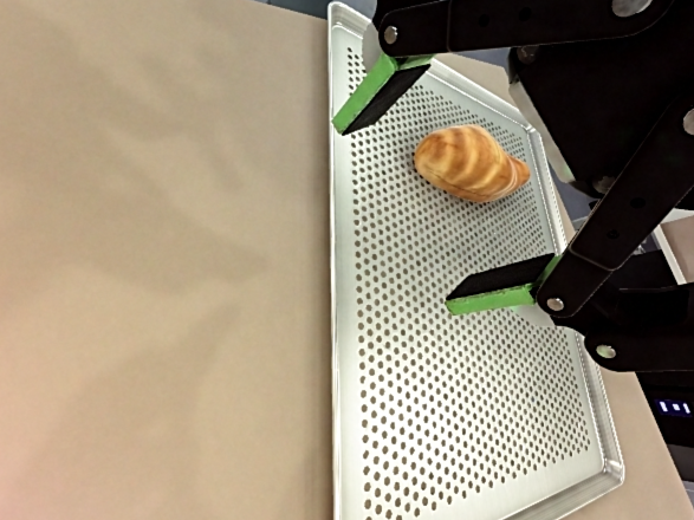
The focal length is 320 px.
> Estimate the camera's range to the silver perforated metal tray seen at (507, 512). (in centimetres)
23.1
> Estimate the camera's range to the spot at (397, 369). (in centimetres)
21.4
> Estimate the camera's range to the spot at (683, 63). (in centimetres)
5.9
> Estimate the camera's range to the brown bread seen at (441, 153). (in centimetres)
25.3
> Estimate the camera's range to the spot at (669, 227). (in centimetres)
101.6
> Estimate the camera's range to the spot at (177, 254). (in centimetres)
16.6
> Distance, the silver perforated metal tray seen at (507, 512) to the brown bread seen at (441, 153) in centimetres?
27.1
